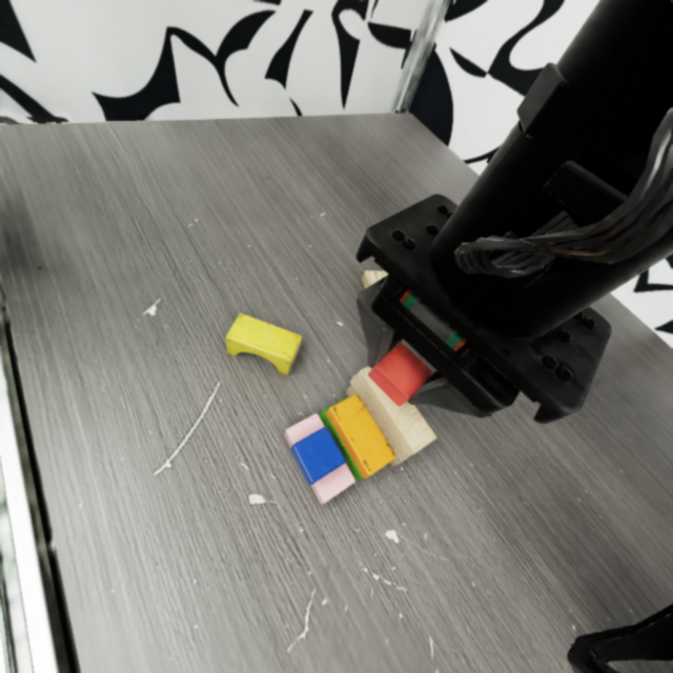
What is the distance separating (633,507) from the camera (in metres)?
0.30

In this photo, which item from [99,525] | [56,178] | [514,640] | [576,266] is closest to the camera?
[576,266]

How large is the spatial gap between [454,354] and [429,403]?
0.06 metres

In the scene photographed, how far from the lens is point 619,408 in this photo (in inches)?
14.23

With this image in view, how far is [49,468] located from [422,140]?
729mm

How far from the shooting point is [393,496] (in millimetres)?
249

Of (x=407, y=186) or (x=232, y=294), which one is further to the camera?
(x=407, y=186)

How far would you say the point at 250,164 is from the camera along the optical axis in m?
0.44

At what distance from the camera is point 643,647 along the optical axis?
13.6 cm

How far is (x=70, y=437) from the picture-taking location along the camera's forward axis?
21.9 cm

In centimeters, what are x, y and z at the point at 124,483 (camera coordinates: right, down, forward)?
(-14.5, 10.1, 21.2)

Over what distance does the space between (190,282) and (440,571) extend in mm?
330

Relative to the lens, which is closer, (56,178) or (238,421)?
(238,421)

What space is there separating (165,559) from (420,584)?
174mm

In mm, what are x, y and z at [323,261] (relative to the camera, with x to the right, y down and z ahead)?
(-16, -90, 372)

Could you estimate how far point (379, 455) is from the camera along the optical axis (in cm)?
23.4

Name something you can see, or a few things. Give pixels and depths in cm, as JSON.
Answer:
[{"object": "yellow block", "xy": [272, 344], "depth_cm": 26.3}, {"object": "orange block", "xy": [365, 435], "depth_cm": 24.0}, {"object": "red block", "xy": [404, 382], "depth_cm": 19.8}, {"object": "blue block", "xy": [320, 463], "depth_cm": 22.0}]

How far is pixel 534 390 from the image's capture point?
0.11m
